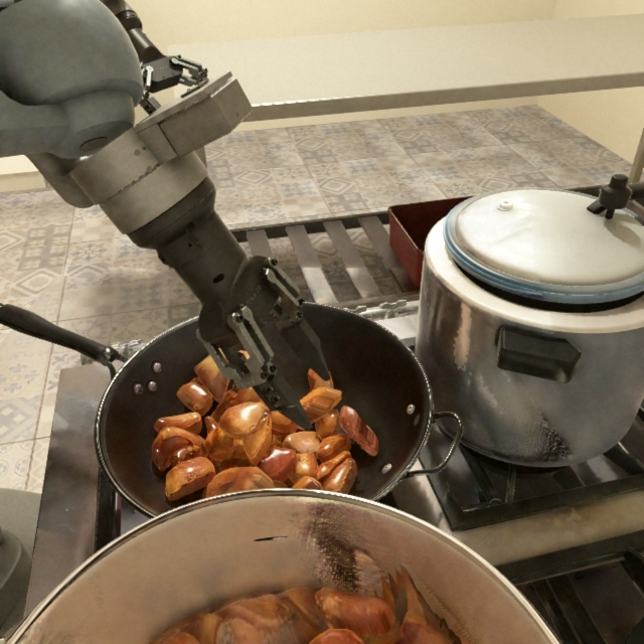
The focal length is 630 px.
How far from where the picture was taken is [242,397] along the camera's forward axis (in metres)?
0.665

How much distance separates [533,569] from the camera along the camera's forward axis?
0.594 metres

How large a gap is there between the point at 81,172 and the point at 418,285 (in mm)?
1742

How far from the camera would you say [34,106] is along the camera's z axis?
0.358 metres

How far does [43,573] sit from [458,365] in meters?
0.453

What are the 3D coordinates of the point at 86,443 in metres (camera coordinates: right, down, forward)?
(-0.277, 0.142, 0.736)

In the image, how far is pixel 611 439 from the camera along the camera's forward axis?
661 millimetres

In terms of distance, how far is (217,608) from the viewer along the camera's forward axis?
51.5 centimetres

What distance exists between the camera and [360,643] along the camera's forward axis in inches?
18.59

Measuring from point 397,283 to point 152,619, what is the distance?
170.4 cm

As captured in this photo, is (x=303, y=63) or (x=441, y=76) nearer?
(x=441, y=76)

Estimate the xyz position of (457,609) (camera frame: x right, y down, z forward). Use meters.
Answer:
(0.100, 0.212, 0.463)

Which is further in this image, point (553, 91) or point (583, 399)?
point (553, 91)

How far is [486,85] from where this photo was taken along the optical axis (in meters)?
1.615

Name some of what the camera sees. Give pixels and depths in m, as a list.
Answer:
- black burner grate (569, 555): 0.603 m
- pressure cooker lid (592, 251): 0.600 m

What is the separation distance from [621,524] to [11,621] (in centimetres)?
100.6

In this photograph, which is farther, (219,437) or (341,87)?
(341,87)

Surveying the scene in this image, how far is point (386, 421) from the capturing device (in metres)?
0.691
